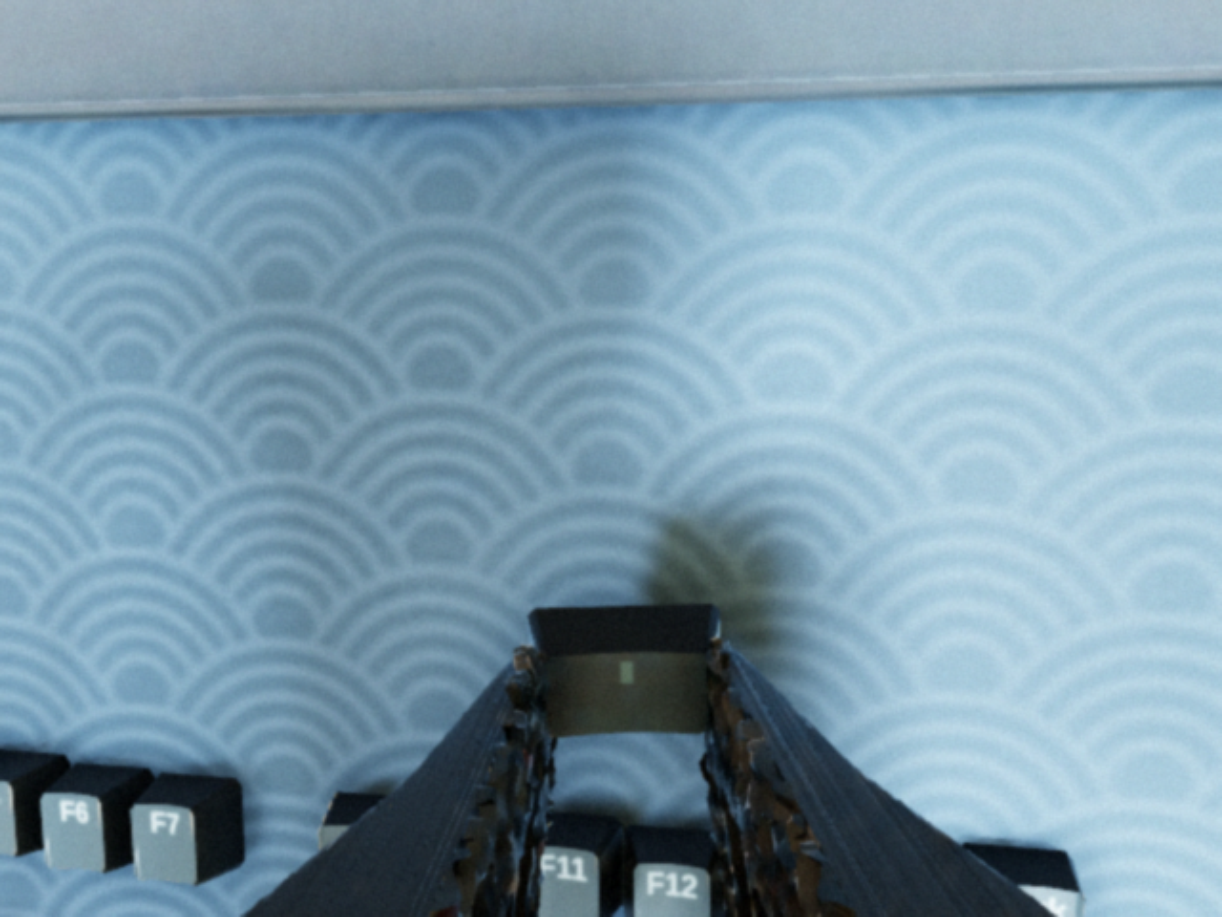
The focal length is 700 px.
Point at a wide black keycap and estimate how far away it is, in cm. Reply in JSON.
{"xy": [594, 671], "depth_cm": 9.3}
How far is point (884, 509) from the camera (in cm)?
11.5
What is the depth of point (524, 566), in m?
0.12
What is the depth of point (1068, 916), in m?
0.11
